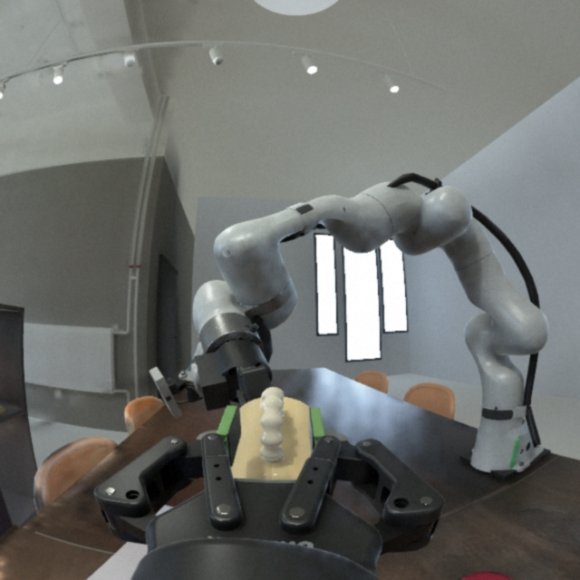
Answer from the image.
viewer distance to point (x=507, y=242): 562 millimeters
point (x=148, y=399) distance to camera: 1259 millimeters
sensor-to-point (x=225, y=263) distance: 416 millimeters
point (x=236, y=325) rearward offset from point (x=246, y=536): 328 millimeters
range to point (x=509, y=439): 497 millimeters
point (x=246, y=430) depth value: 224 millimeters
